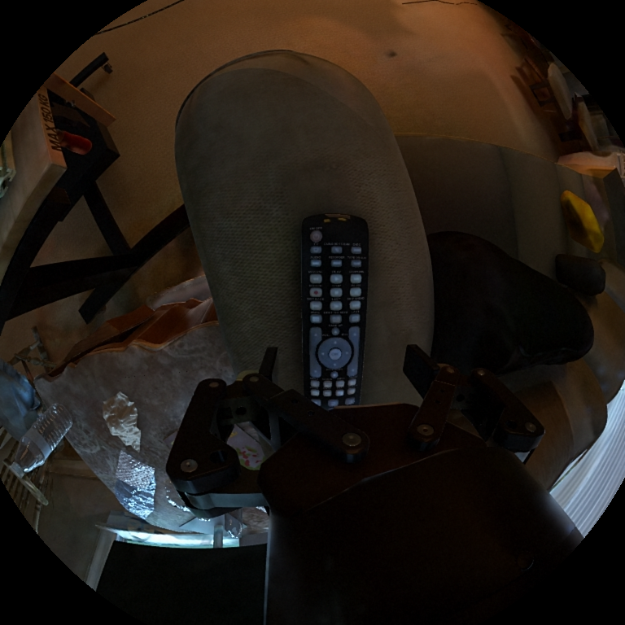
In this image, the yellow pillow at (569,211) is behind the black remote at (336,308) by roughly thirty-six centimetres.
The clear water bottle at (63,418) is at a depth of twenty-seven centimetres.
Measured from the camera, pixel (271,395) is ten centimetres away.
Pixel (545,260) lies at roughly sixty centimetres from the camera.
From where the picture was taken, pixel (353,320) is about eighteen centimetres away.
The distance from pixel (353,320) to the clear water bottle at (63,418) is fifty-nine centimetres.
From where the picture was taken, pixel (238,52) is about fifty-eight centimetres away.
